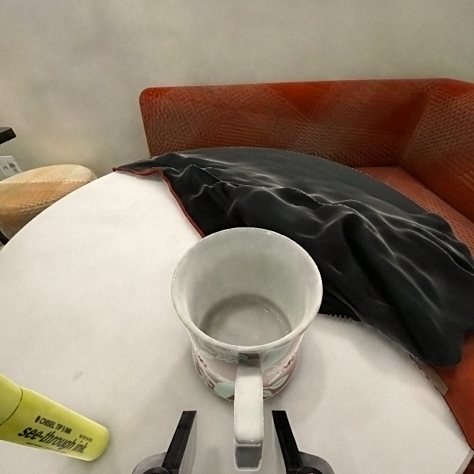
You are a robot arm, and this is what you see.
Please estimate how far the mug at (230, 275) lies ahead of the gripper tips along its pointing axis. Answer: 6.9 cm
Is the point at (144, 321) or the point at (151, 426) nearer my end effector? Answer: The point at (151, 426)
Which vertical adjustment, up or down in the camera picture, aims the jaws straight at the mug at (230, 275)? Answer: Up
With respect to the gripper, is the point at (278, 312) located on the left or on the right? Answer: Right
How far in front of the tool tip does the point at (278, 312) sit along the gripper's pointing direction, ignoring sideways offset? Answer: 8.3 cm
